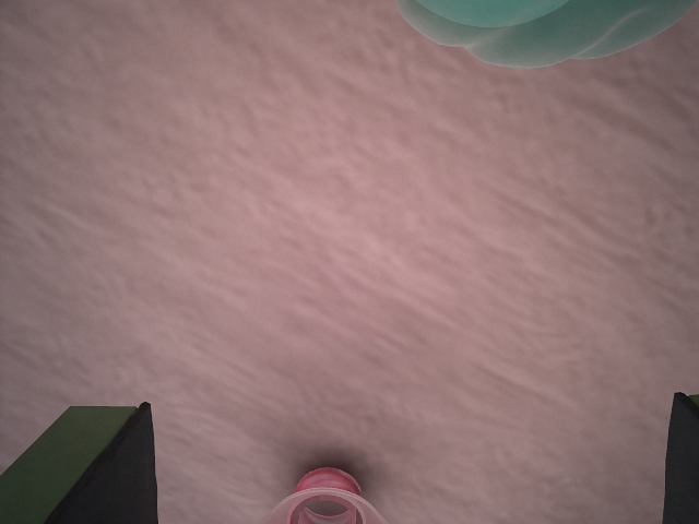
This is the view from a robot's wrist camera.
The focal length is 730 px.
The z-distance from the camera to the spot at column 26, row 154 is 0.23 m.
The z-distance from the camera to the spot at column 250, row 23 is 0.22 m.
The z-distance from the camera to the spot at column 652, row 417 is 0.27 m.
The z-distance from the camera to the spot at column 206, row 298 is 0.25 m.
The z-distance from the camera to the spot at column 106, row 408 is 0.08 m.
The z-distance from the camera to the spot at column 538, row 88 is 0.22 m.
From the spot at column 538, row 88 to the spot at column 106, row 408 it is 0.18 m.
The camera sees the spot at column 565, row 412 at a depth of 0.27 m.
